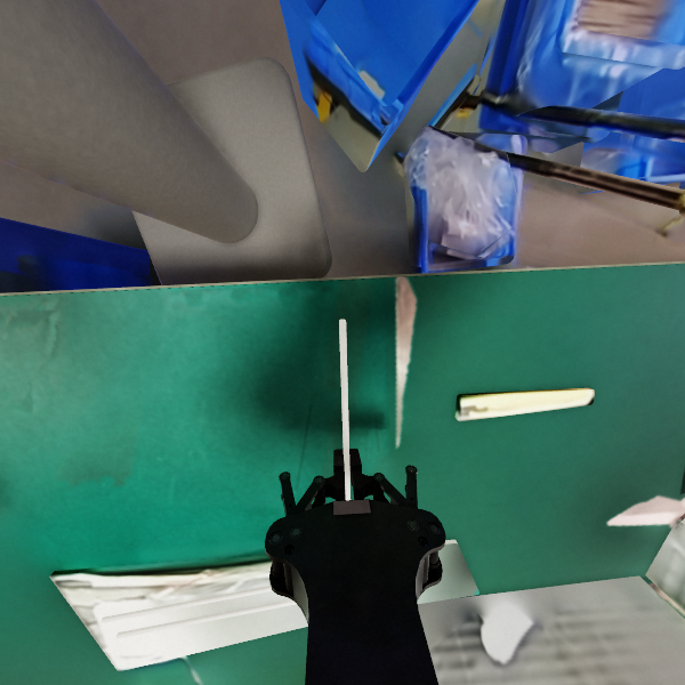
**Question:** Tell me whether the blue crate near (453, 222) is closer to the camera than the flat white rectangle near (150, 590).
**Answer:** No

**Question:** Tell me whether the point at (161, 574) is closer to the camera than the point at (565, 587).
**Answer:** Yes

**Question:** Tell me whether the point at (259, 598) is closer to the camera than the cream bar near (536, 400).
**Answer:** No

